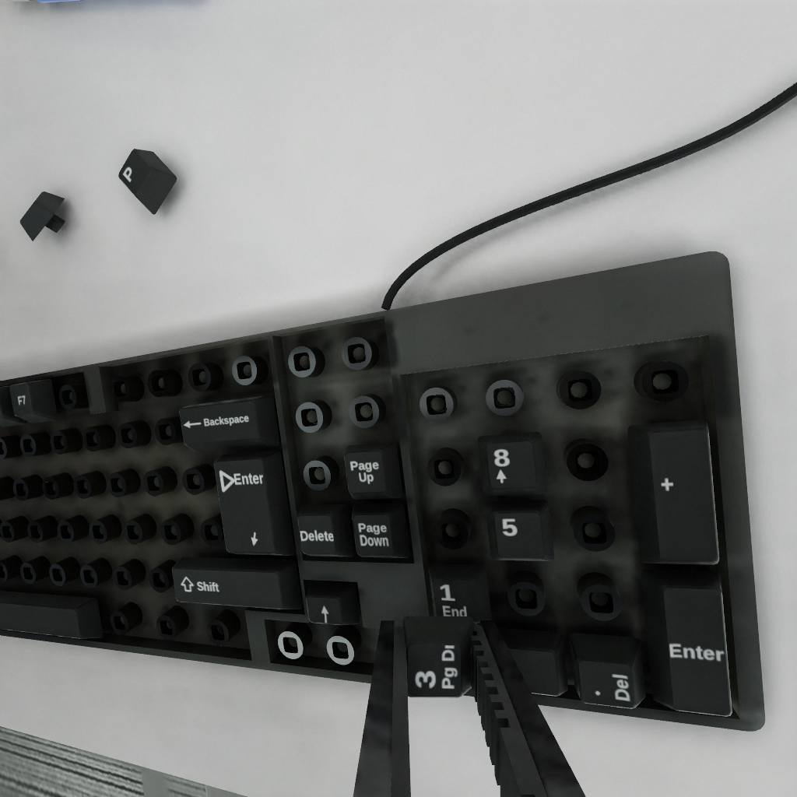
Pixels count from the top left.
[request] I want to know the distance between the gripper fingertips and the loose black keycap at pixel 144,166. Give it in cm.
[reply] The Euclidean distance from the gripper fingertips to the loose black keycap at pixel 144,166 is 19.6cm.
